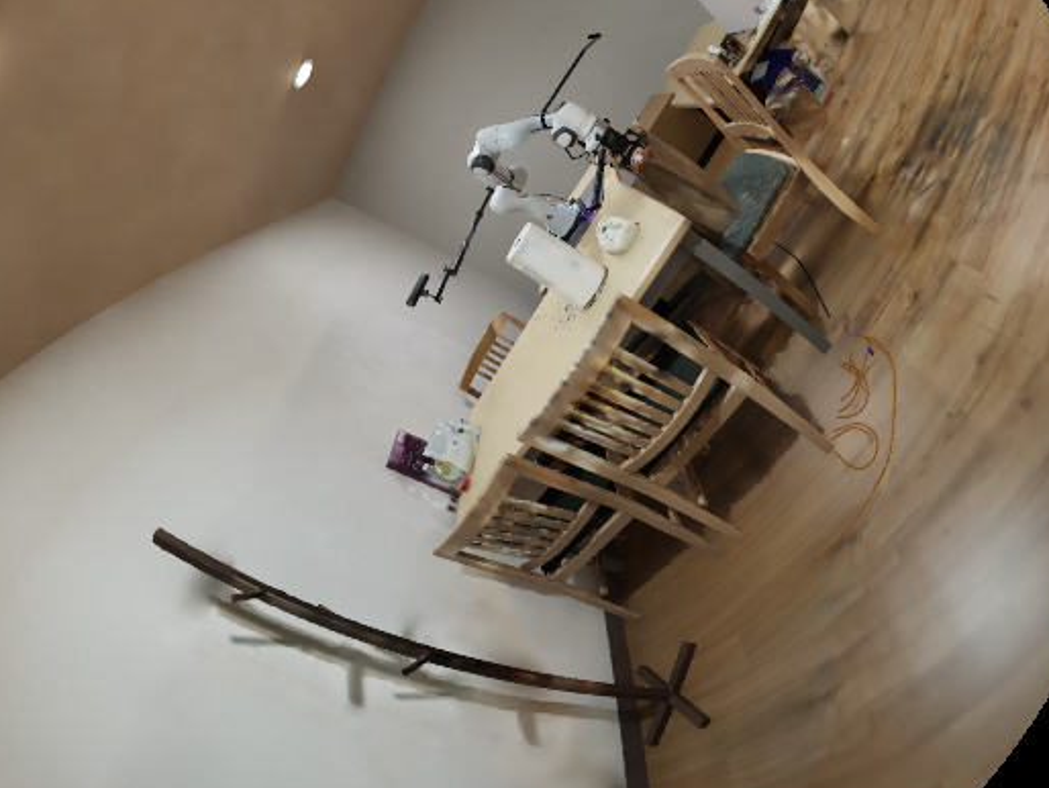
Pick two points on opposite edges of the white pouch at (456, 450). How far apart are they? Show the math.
Real size ≈ 20.7 cm
Endpoints: (428, 441), (477, 458)
Size in the image = √((477 - 428)² + (458 - 441)²) = 52 px
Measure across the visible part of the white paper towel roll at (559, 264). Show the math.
Real size ≈ 15.4 cm
Endpoints: (545, 287), (571, 245)
Size in the image = √((571 - 545)² + (287 - 245)²) = 49 px
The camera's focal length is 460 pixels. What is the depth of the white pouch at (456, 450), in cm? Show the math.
Distance from the camera = focal length × real size / size in the image = 460 × 20.7 / 52 = 183.1 cm
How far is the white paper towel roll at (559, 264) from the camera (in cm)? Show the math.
Distance from the camera = focal length × real size / size in the image = 460 × 15.4 / 49 = 144.6 cm
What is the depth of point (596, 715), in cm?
114.2
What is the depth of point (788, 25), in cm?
163.7
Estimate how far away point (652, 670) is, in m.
1.26
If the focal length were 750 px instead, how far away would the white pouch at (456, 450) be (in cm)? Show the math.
Distance from the camera = focal length × real size / size in the image = 750 × 20.7 / 52 = 298.6 cm
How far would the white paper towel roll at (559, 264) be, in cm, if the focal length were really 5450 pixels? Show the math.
Distance from the camera = focal length × real size / size in the image = 5450 × 15.4 / 49 = 1712.9 cm
